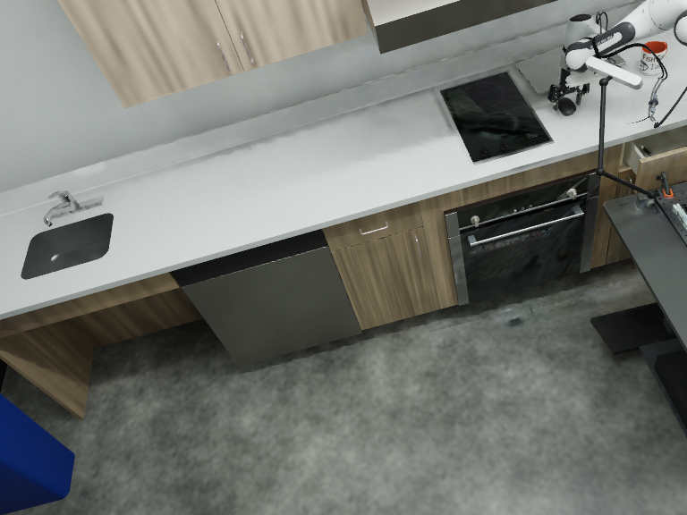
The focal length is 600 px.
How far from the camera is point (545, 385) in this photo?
2.504m

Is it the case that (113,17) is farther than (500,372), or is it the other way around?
(500,372)

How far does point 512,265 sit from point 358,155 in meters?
0.806

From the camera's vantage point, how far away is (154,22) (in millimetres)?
1843

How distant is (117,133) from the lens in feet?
8.203

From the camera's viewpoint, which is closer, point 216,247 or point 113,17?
point 113,17

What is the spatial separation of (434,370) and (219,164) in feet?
4.289

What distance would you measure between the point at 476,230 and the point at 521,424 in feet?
2.671

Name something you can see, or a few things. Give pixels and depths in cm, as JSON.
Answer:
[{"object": "oven door", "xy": [536, 235], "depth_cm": 241.7}]

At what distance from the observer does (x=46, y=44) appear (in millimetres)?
2183

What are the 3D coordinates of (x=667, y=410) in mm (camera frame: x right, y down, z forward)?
(1261, 597, 2323)

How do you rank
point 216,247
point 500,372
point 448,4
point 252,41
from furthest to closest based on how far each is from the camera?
point 500,372 → point 216,247 → point 252,41 → point 448,4

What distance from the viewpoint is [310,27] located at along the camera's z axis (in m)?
1.930

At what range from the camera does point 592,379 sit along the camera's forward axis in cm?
247.3

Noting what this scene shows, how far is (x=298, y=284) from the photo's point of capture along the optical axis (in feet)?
8.043

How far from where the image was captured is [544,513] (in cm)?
219.5

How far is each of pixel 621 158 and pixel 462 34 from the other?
793 mm

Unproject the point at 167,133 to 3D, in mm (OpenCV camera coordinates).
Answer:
(-747, -526, 2538)
